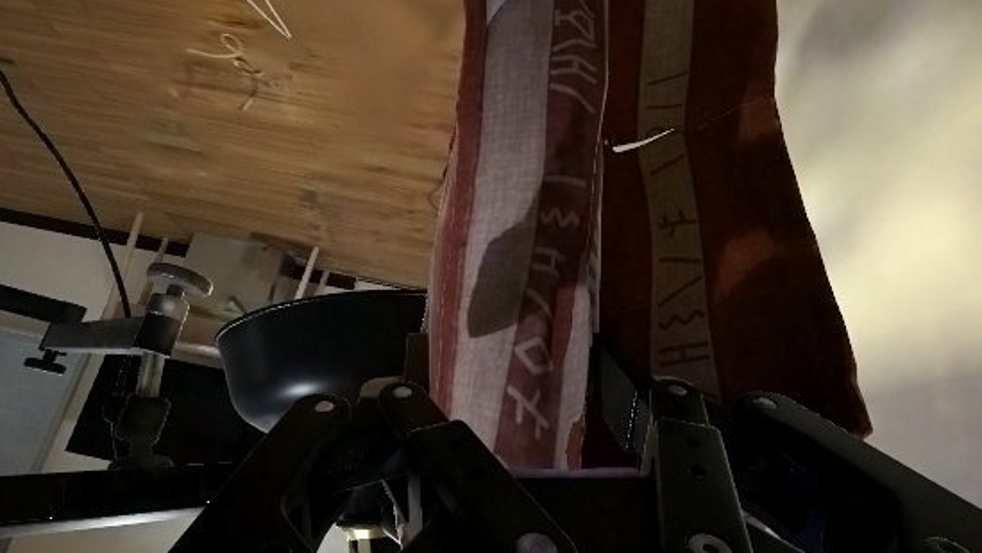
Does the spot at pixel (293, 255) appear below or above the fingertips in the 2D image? Above.
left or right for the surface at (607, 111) Right.
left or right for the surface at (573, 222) Right.
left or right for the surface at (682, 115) Right.
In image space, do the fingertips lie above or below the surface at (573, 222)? Below.
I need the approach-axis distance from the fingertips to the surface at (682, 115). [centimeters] Approx. 10.2cm.
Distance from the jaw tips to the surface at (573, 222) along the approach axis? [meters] Approx. 0.012m.
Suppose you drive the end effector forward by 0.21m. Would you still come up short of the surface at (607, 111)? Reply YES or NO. NO.
